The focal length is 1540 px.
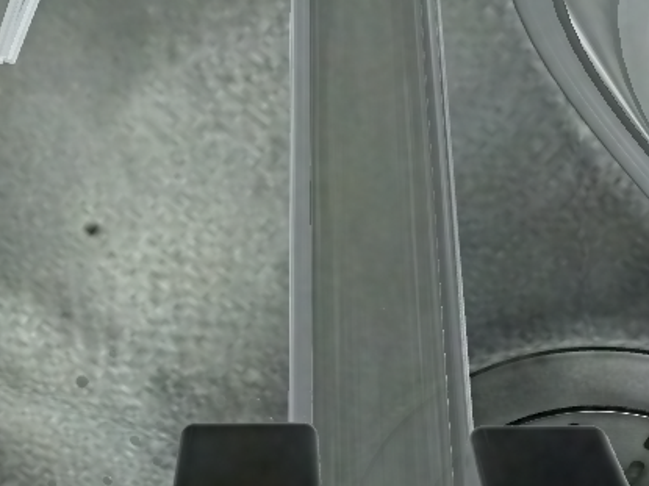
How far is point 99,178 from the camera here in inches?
12.25

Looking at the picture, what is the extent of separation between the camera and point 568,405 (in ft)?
1.052

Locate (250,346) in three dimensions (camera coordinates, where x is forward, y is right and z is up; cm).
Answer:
(32.2, -1.5, -2.2)

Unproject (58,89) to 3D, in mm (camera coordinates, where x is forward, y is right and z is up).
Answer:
(305, -52, 30)

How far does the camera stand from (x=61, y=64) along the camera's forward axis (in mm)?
302

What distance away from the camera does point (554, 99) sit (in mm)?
288

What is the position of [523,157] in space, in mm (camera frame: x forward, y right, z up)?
(293, 38, 16)

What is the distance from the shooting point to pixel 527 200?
11.70 inches

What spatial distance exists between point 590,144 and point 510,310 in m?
0.039

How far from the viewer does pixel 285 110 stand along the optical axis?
29.8cm

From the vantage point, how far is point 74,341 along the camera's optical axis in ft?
1.078

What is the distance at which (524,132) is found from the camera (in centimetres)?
29.1

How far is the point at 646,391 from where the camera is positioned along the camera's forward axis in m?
0.315
